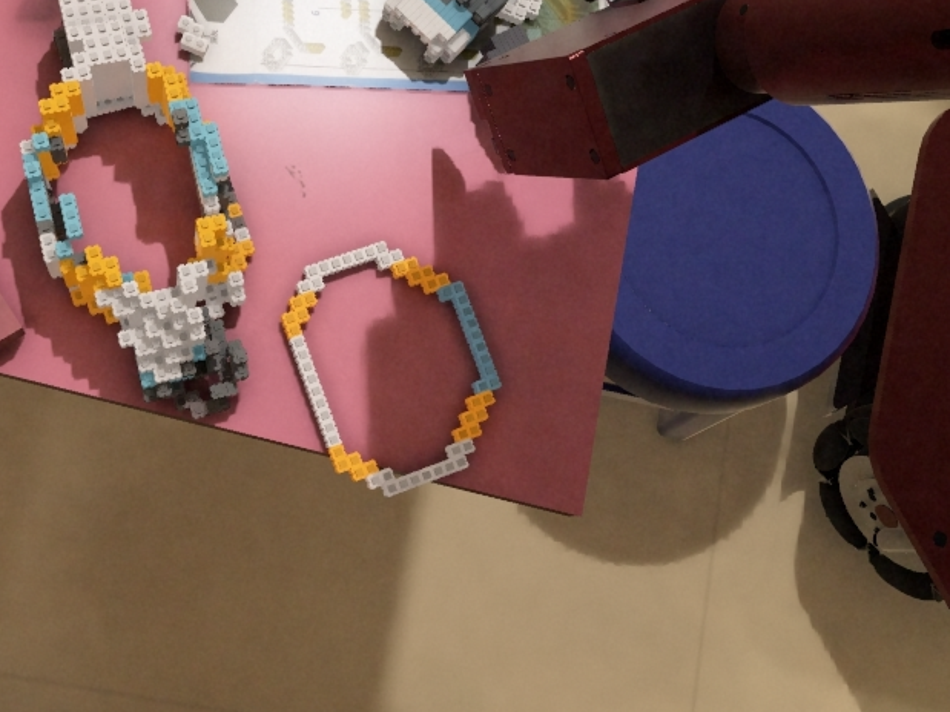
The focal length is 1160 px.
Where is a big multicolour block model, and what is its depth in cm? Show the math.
Location: (95, 56)
Edges: (38, 230), (228, 173)
Apparent size = √((228 − 38)² + (230 − 173)²) = 198 px
True size ≈ 8.2 cm
Depth = focal length × true size ÷ apparent size = 1160 × 8.2 ÷ 198 = 48.0 cm
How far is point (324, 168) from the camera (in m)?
0.544
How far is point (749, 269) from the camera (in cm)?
92.2
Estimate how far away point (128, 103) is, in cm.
52.5
